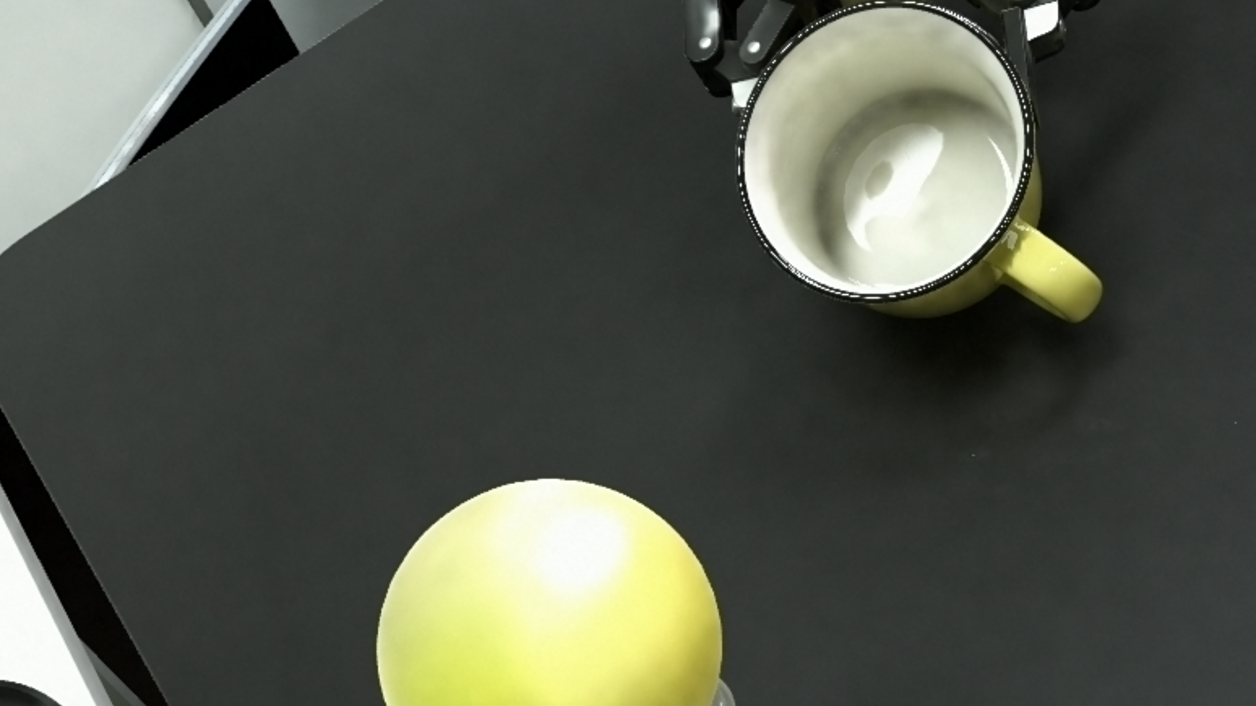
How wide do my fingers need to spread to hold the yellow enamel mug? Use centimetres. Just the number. 9.2
